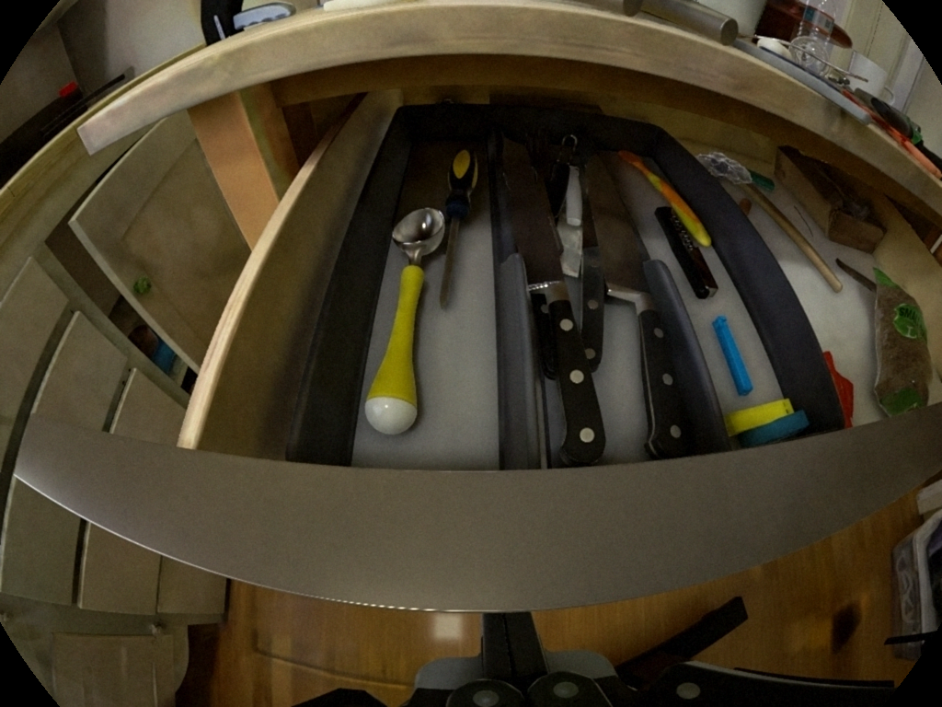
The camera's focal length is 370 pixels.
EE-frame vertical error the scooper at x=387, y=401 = up: 54 mm
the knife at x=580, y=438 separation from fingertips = 113 mm
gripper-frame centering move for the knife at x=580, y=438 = right: 48 mm; up: 35 mm
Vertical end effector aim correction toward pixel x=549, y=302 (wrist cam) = up
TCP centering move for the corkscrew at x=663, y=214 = right: 174 mm; up: 219 mm
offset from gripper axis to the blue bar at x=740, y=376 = right: 176 mm; up: 64 mm
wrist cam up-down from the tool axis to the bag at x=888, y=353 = up: 80 mm
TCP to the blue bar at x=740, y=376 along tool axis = 122 mm
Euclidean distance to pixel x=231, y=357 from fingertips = 137 mm
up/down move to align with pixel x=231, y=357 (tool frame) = up: 72 mm
